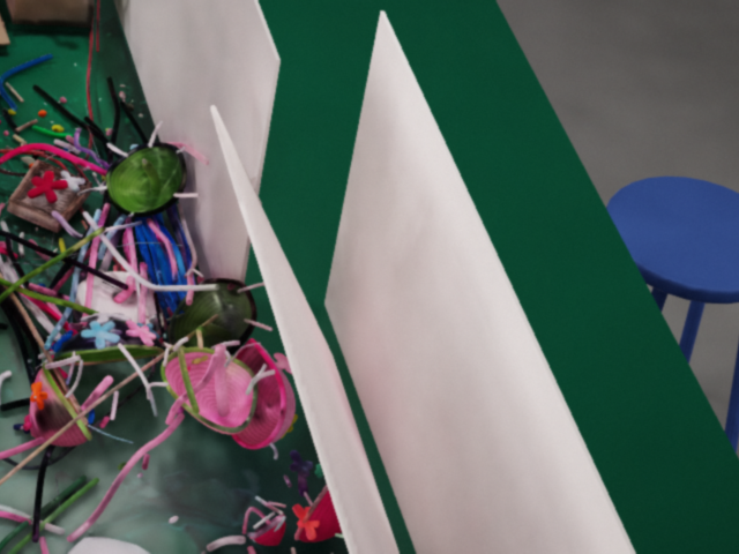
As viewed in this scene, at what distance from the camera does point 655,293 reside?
383.0 centimetres

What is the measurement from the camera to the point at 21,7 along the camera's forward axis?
11.402ft

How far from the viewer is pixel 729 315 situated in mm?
4473

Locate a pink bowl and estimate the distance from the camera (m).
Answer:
[57,402], 2.769 m

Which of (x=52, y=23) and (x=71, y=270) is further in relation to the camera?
(x=52, y=23)

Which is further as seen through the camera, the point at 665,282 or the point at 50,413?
the point at 665,282

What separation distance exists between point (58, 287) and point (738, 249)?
1.296 m

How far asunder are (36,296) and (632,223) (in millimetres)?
1239

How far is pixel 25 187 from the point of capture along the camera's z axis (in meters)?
3.151

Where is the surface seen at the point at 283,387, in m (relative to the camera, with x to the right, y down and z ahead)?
(-0.100, 0.128, 2.788)

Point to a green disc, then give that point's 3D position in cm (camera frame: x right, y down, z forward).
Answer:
[141,179], at (-30.2, -12.9, 317.2)

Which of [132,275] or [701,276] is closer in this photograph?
[132,275]

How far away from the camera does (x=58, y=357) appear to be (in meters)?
2.845

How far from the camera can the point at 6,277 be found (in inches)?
118.95

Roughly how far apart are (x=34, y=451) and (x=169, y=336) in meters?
0.299

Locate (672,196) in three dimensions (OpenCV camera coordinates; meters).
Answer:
(0.501, -0.133, 3.954)

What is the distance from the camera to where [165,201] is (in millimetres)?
3144

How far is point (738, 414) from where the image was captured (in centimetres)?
401.6

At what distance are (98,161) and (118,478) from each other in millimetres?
631

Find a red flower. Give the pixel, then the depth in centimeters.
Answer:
(49, 188), 313.0 centimeters
